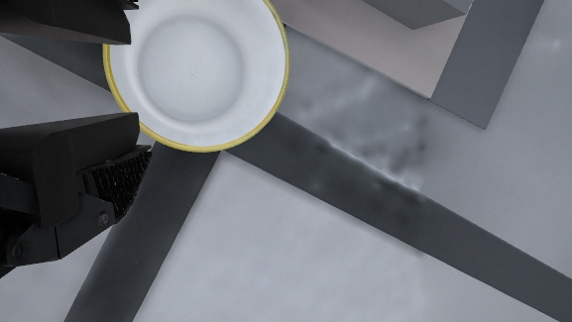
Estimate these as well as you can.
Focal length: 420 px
Determine whether the spot at pixel 159,2 is located at a distance greater than 0.6 metres from the camera.
No.

How far is the spot at pixel 368,27 from me, looking through this camera in metres?
Roughly 0.35 metres.

Roughly how far is the spot at pixel 4,24 from the spot at pixel 118,23 in the actual scene in metres?
Roughly 0.06 metres.

Which has the lower depth value, the spot at pixel 76,141 or the spot at pixel 261,10?
The spot at pixel 76,141.

I'd like to know the distance between the spot at pixel 233,23 and the spot at pixel 261,10. Give it in metres.
Roughly 0.05 metres.

